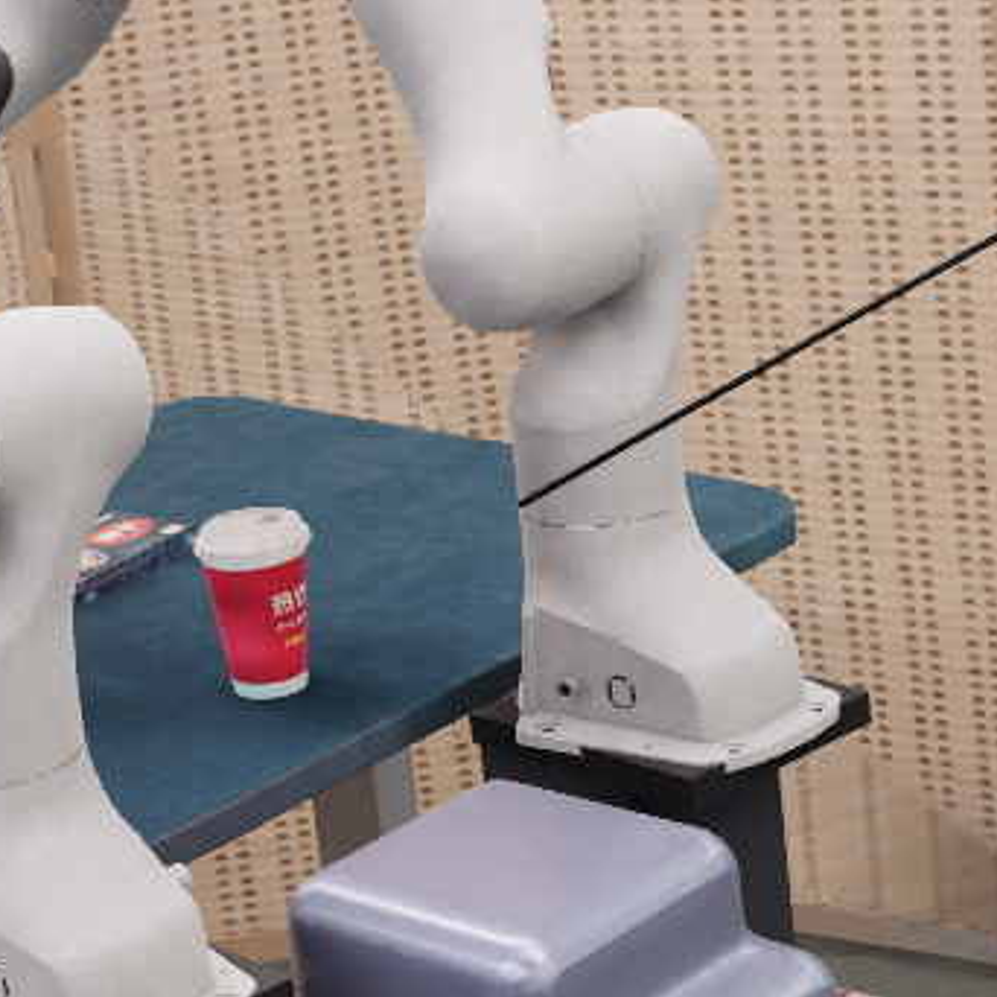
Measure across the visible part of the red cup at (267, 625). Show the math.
True span ≈ 6.1 cm
Opposite edges: (218, 631), (305, 621)
Apparent span = sqrt((305 - 218)^2 + (631 - 621)^2) = 88 px
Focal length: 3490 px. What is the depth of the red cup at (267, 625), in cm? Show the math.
Distance from the camera = focal length * true span / apparent span = 3490 * 6.1 / 88 = 241.9 cm
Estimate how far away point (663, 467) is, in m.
2.255
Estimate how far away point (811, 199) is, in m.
3.332
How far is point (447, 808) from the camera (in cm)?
215.0
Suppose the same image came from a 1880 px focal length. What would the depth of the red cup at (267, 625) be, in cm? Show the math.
Distance from the camera = focal length * true span / apparent span = 1880 * 6.1 / 88 = 130.3 cm
